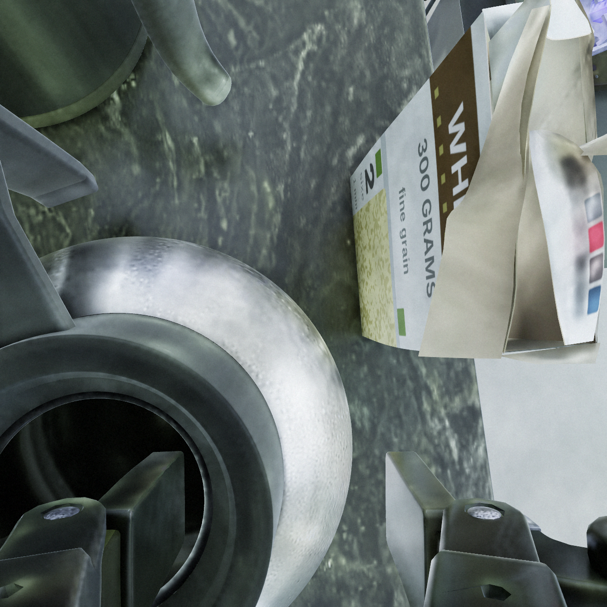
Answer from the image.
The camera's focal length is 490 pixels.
> Please verify whether the lens is less than 200 millimetres from the point at (263, 504).
(A) Yes
(B) No
(A) Yes
> Checking: how far is the point at (97, 443) from the food package @ (501, 145)?
(A) 661 millimetres
(B) 1099 millimetres
(C) 397 millimetres
(D) 239 millimetres
(D) 239 millimetres
> If I'm looking through this camera, how far away is the food package @ (501, 145)?
(A) 86 millimetres
(B) 124 millimetres
(B) 124 millimetres
> Please identify which of the point at (604, 418) and the point at (54, 88) is nearest the camera.
(A) the point at (604, 418)
(B) the point at (54, 88)
(B) the point at (54, 88)
> Compute the norm of the vector from the point at (156, 278) to the point at (54, 88).
(A) 155 millimetres
(B) 82 millimetres
(C) 44 millimetres
(D) 23 millimetres
(A) 155 millimetres
> Where along the depth axis is the point at (92, 391), counting from the camera?
(A) 348 millimetres
(B) 572 millimetres
(C) 129 millimetres
(D) 212 millimetres
(C) 129 millimetres
> Less than 77 millimetres from the camera: is that where the point at (174, 411) is?
(A) No
(B) Yes
(A) No
